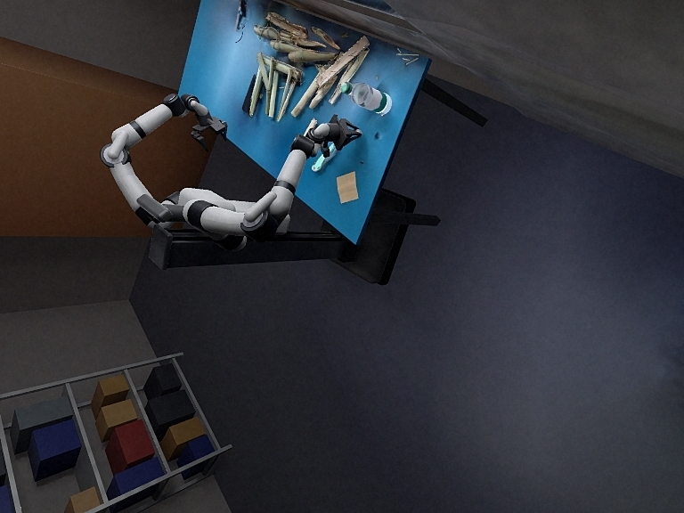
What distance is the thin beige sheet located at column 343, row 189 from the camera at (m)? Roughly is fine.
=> 1.4 metres
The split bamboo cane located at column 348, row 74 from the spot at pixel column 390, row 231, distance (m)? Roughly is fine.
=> 0.8 metres
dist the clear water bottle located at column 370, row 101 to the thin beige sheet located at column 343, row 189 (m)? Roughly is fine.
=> 0.3 metres
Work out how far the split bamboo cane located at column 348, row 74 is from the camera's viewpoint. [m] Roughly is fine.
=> 1.4 metres
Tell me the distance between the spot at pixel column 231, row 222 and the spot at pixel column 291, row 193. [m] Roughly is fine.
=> 0.2 metres
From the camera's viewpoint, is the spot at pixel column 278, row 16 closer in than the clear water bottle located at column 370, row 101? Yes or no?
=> No
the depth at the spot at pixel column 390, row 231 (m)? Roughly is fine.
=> 2.0 metres
